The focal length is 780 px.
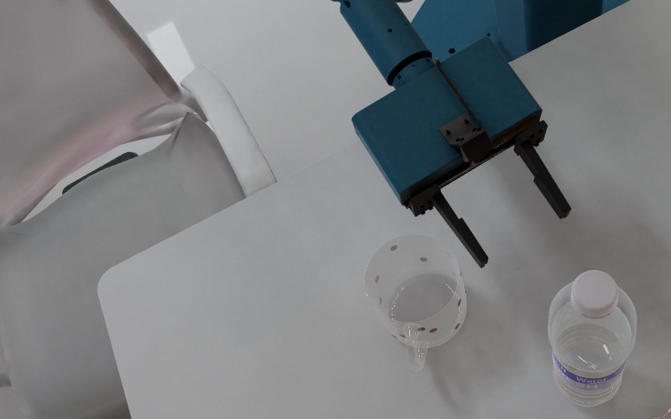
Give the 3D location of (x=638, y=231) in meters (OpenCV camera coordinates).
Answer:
(0.304, 0.022, 0.773)

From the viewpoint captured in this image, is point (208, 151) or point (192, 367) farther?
point (208, 151)

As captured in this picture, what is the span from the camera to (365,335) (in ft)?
2.617

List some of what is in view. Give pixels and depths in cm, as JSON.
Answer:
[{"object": "clear cup", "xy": [403, 266], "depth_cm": 79.4}]

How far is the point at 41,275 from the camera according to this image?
1307 millimetres

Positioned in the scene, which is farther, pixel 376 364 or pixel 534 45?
pixel 534 45

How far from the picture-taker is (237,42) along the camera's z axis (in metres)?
2.047

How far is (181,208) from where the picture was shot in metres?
1.297

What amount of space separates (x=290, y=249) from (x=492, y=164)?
0.241 metres

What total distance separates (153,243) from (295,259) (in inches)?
19.34

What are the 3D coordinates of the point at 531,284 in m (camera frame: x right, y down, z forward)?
(0.197, 0.076, 0.777)

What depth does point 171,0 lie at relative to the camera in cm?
218.4

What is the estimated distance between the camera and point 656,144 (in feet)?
2.663

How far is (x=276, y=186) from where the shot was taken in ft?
2.984

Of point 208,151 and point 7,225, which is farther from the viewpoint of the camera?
point 7,225

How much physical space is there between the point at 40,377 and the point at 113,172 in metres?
0.365

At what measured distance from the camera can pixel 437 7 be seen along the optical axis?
1.552 metres

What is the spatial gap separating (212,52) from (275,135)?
345mm
